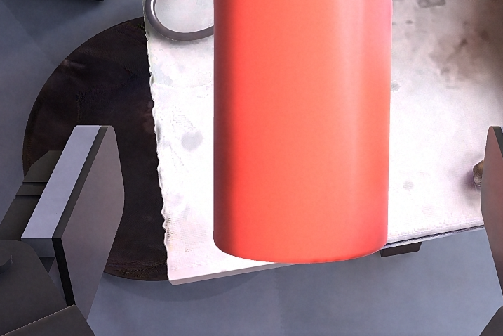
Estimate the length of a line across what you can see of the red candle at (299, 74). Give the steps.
True size ≈ 3.7 cm
Endpoints: (213, 74), (390, 74)
Size in pixels = 390 - 213 = 177 px
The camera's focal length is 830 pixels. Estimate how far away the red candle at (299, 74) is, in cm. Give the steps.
Distance = focal length * true size / size in pixels = 830 * 3.7 / 177 = 17.4 cm
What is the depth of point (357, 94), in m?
0.165
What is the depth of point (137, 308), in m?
0.826
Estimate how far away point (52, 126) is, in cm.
86.0
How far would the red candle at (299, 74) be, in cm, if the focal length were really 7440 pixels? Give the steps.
Distance = focal length * true size / size in pixels = 7440 * 3.7 / 177 = 155.5 cm
